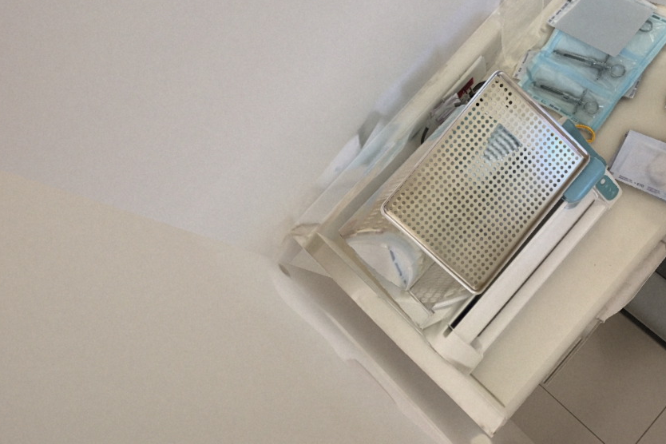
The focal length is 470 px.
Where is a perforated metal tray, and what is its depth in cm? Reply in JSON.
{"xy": [418, 168], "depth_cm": 74.6}
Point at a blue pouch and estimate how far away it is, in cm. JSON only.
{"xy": [584, 95], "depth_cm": 93.2}
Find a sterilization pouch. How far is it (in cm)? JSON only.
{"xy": [596, 13], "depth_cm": 97.0}
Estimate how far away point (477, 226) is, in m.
0.863
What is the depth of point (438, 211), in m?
0.758
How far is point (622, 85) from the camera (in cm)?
91.9
